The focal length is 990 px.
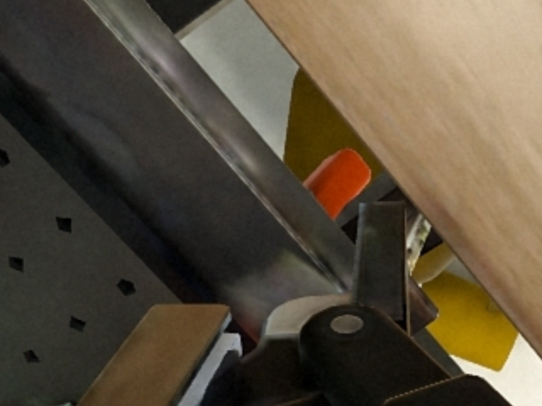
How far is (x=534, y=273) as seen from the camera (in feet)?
0.875

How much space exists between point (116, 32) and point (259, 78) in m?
0.815

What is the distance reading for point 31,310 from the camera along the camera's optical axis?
0.318 metres

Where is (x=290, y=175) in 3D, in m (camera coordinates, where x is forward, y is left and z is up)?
(0.297, -0.006, 0.008)

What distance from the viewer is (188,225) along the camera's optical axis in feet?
0.970

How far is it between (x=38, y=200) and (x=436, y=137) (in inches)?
4.57

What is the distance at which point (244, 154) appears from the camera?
0.286m

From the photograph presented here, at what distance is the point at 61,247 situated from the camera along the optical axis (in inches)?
11.84

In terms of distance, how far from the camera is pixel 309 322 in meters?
0.120

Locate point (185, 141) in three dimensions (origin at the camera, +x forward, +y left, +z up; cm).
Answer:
(28.2, 2.3, 1.7)

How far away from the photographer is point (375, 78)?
10.15 inches

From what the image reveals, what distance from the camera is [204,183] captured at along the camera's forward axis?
0.940 ft

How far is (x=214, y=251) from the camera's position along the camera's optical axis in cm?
29.7

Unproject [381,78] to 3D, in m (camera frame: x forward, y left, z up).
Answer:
(0.257, -0.029, 0.032)
